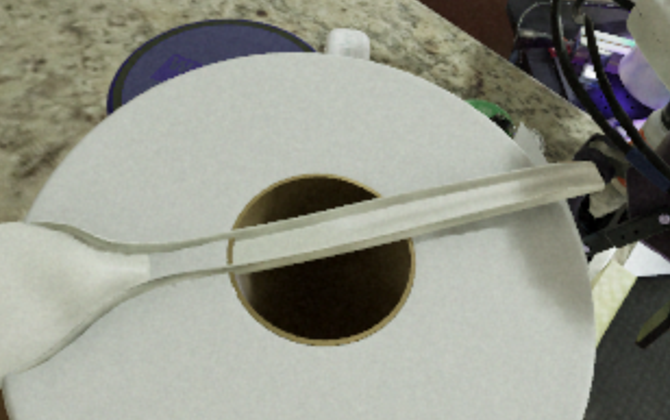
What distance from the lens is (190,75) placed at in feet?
0.493

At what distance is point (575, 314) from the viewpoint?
0.115m

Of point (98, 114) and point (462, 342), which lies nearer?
point (462, 342)

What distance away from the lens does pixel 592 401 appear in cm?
128.1

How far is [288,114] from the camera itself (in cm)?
14.4

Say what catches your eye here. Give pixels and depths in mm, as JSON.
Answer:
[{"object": "white paper towel roll", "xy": [425, 394], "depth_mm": 108}]

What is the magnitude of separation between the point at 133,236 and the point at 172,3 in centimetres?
51.6

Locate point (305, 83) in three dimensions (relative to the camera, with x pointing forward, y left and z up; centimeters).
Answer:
(15.0, 0.7, 3.6)

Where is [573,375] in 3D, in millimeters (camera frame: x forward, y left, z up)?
(109, -53, -36)

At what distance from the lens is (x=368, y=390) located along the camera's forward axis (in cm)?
10.9

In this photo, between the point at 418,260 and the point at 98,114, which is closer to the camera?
the point at 418,260

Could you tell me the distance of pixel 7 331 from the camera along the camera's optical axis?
4.41 inches

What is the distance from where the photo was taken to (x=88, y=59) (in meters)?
0.532

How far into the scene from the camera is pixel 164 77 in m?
0.293

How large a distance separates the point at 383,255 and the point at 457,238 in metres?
0.032

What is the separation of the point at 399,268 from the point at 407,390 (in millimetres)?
40

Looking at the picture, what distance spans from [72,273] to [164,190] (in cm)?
2.6

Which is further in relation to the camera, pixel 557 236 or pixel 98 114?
pixel 98 114
